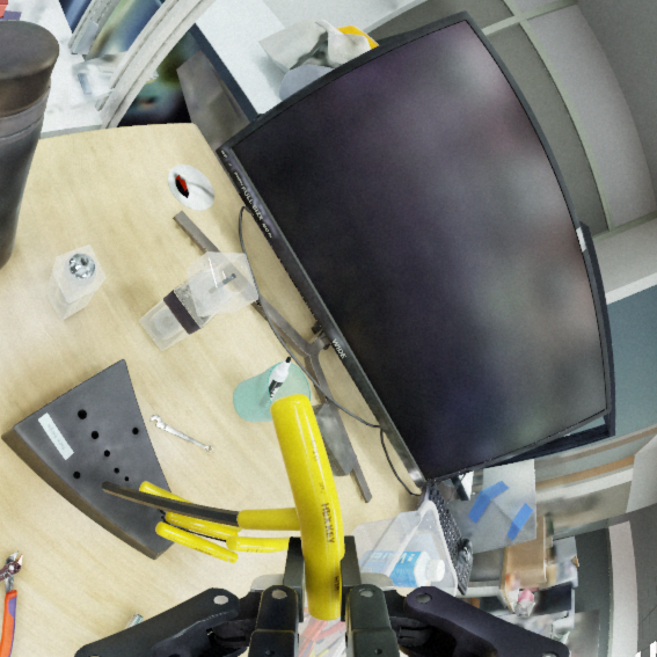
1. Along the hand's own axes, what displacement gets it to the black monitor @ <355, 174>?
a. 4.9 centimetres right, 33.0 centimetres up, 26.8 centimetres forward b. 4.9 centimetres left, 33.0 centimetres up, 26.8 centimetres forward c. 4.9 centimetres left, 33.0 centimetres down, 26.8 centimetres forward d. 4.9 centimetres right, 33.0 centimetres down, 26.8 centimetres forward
a.
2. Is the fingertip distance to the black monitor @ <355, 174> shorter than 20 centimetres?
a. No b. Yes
a.
